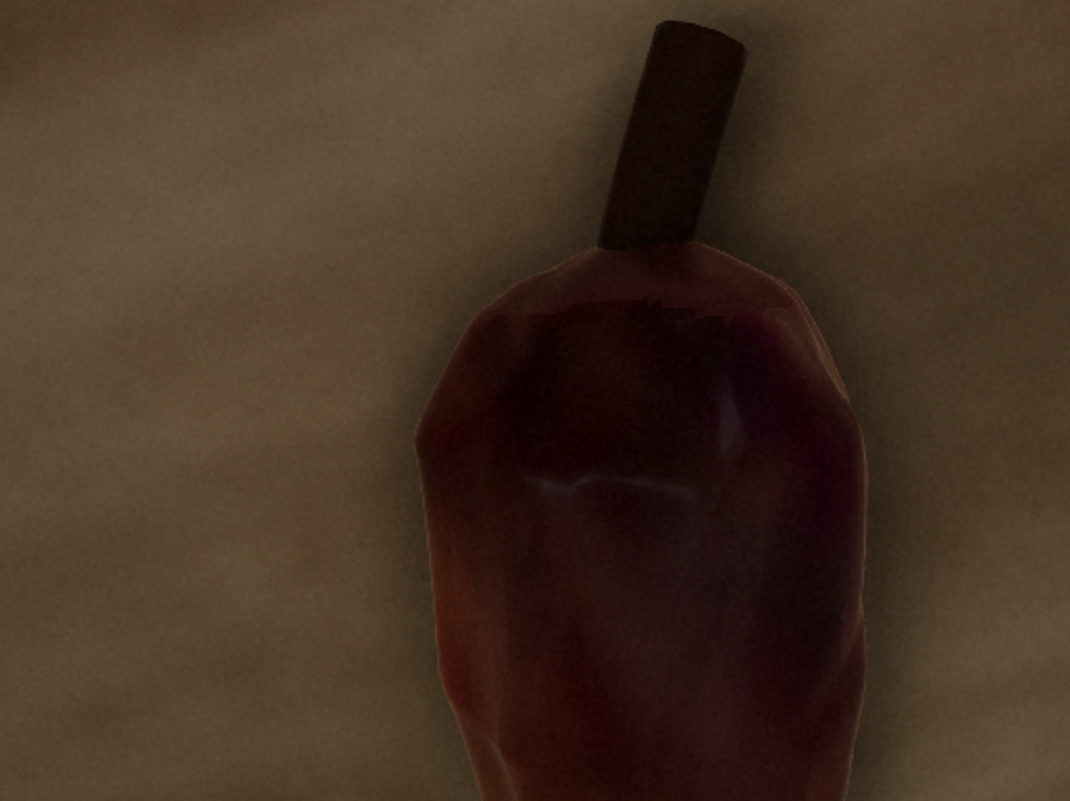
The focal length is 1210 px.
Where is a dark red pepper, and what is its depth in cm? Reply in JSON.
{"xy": [596, 442], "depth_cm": 11.4}
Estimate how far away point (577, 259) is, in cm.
12.3
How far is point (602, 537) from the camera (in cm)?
11.5
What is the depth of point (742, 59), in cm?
11.9
